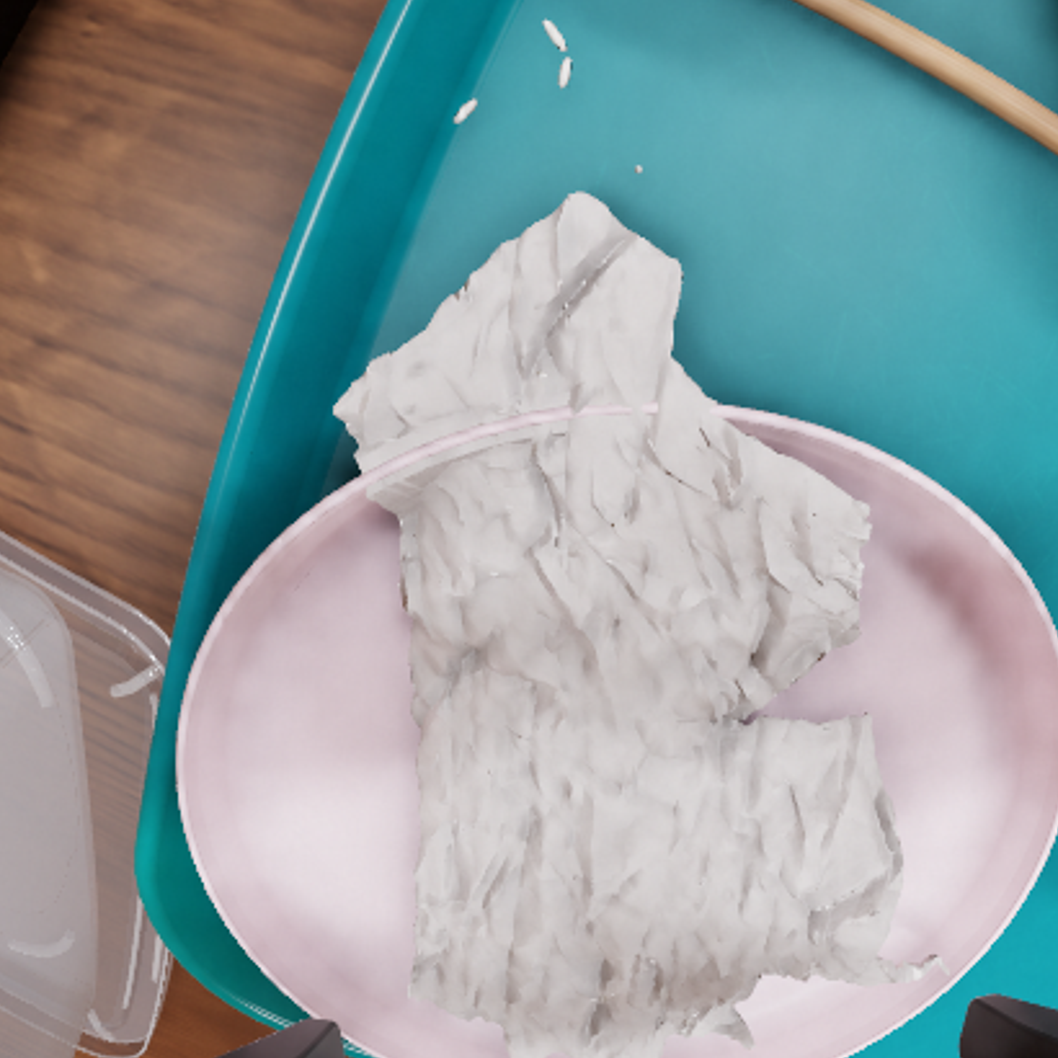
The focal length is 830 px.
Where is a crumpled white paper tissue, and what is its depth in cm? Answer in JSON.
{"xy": [571, 685], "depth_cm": 14.7}
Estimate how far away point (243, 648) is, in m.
0.148
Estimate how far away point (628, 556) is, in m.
0.134
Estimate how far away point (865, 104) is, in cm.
13.2
